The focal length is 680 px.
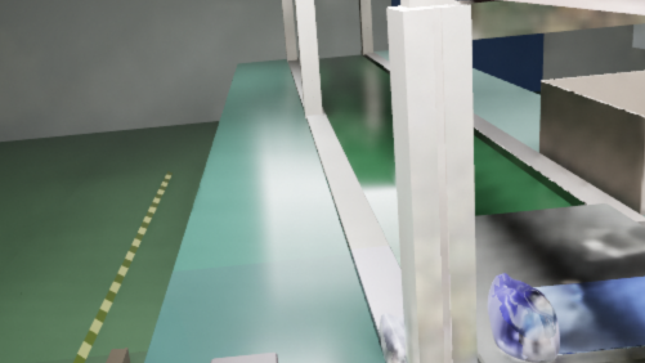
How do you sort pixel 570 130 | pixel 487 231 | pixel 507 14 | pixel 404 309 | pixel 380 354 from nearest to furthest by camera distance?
pixel 507 14, pixel 404 309, pixel 380 354, pixel 487 231, pixel 570 130

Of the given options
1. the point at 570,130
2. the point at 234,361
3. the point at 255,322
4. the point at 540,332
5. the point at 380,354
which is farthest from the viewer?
the point at 570,130

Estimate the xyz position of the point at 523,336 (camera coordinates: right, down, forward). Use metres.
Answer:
(0.234, 0.181, 0.797)

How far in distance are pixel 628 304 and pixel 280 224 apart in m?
0.765

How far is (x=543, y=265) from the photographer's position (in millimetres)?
1066

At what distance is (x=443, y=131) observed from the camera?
2.031ft

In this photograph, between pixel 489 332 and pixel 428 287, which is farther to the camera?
pixel 489 332

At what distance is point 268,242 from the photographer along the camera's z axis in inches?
54.92

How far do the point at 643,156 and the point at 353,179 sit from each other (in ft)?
2.209

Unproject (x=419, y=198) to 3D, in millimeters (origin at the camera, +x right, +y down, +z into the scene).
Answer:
(88, 16, 629)

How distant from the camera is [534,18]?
23.91 inches

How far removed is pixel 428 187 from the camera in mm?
627

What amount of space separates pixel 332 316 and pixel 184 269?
1.182 ft

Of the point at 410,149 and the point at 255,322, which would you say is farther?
the point at 255,322

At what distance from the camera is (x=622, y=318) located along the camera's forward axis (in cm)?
88.8

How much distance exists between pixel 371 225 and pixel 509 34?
84.1 centimetres

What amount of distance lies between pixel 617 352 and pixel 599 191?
30.59 inches

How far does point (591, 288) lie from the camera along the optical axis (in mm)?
974

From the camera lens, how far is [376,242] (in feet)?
4.352

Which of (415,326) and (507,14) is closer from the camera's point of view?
(507,14)

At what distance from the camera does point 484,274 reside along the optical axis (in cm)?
105.0

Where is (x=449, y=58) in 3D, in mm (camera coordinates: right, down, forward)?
(109, -105, 598)

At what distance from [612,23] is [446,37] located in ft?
0.492
